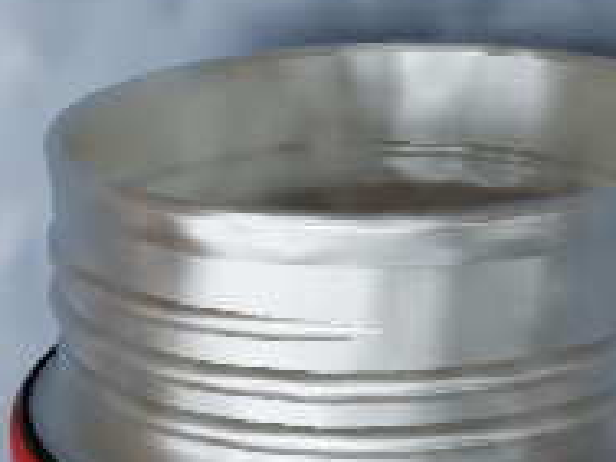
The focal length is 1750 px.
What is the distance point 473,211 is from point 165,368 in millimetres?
26

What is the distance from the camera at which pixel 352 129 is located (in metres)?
0.171

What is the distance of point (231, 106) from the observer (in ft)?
0.548

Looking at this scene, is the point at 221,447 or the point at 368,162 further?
the point at 368,162

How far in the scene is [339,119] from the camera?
17.1cm

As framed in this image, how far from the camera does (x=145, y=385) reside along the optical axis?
13.0cm

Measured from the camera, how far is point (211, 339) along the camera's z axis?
0.124 metres

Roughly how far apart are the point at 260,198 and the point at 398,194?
0.045ft

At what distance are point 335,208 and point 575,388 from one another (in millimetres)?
52

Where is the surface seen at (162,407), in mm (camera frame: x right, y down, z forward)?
(-11, 13, 128)

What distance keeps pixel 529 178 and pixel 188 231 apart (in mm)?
55

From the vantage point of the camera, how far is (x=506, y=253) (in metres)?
0.119

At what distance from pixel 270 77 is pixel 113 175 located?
2.0 cm

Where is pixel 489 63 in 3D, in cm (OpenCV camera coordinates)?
(1.7, -1.6, 16.7)

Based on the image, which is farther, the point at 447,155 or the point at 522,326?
the point at 447,155

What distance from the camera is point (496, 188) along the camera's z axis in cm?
17.0

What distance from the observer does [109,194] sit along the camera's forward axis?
127mm

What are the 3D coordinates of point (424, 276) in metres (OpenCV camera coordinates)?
(0.008, 0.003, 0.119)

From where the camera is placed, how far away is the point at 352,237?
118mm

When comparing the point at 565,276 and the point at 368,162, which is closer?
the point at 565,276
